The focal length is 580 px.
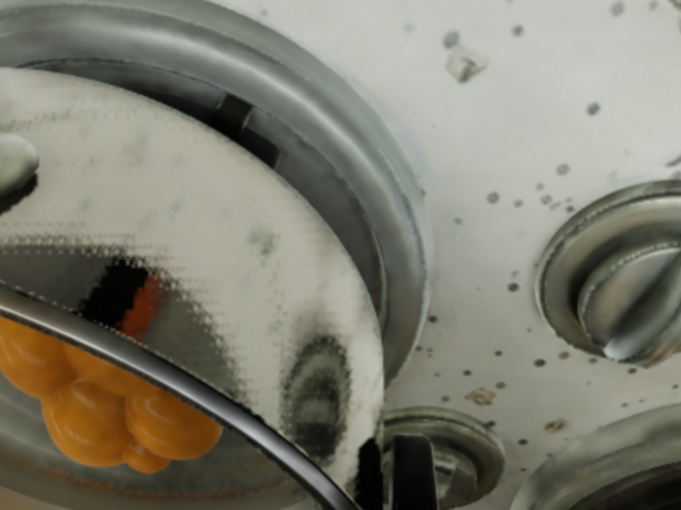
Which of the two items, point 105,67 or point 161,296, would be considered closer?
point 161,296

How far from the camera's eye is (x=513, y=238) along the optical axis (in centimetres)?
13.9

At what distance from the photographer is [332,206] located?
5.26 inches

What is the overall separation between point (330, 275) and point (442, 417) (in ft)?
0.325

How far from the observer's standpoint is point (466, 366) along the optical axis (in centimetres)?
16.7

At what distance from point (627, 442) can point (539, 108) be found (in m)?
0.109

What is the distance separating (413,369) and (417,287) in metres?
0.041

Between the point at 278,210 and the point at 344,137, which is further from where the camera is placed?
the point at 344,137

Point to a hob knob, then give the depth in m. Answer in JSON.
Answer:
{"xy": [628, 309], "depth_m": 0.134}

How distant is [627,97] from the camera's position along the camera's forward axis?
11.7 cm

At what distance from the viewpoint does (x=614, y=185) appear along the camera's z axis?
0.422 feet

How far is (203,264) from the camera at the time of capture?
0.072m

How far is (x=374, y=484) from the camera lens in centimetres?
8.4

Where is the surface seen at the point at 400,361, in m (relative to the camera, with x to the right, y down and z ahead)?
(0.016, 0.028, 0.152)

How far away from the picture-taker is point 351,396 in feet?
0.276

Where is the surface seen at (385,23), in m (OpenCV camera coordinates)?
(0.009, -0.045, 0.114)

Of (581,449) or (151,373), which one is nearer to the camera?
(151,373)

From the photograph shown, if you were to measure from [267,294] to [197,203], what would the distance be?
0.61 inches
